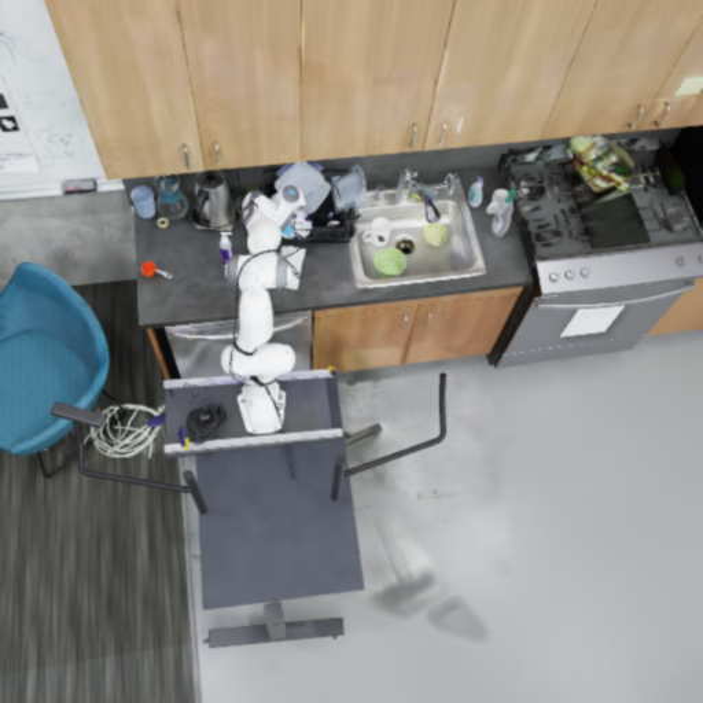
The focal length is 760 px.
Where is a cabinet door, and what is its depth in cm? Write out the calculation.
Location: (238, 69)
Endpoints: (192, 85), (300, 85)
Span in the image = 300 - 192 = 108 px
Real span ≈ 34.0 cm
Depth = focal length × real span / span in the image = 760 × 34.0 / 108 = 239.3 cm
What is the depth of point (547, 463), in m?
3.764
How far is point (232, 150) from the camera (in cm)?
265.1
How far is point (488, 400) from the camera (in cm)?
389.6
